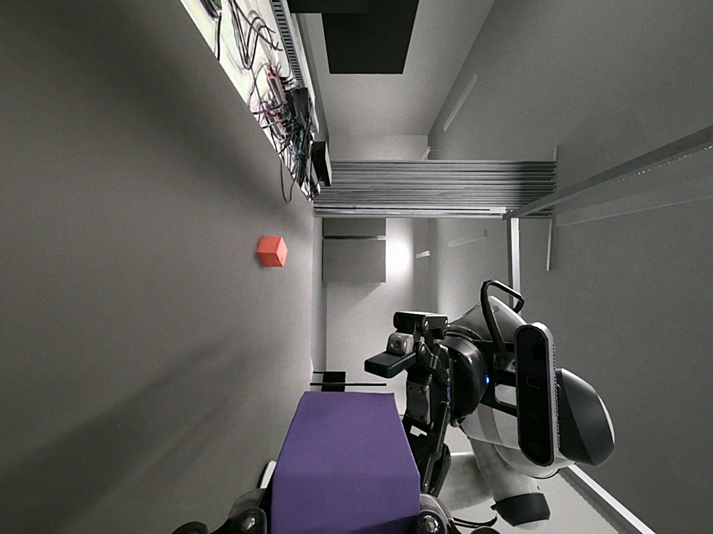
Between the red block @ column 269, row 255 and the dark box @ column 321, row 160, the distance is 71.7cm.
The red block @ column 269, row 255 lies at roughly 60.1cm from the camera.
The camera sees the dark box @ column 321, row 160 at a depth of 112.0cm.
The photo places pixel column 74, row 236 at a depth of 21.2cm.
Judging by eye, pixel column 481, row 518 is 77.6cm from the camera.
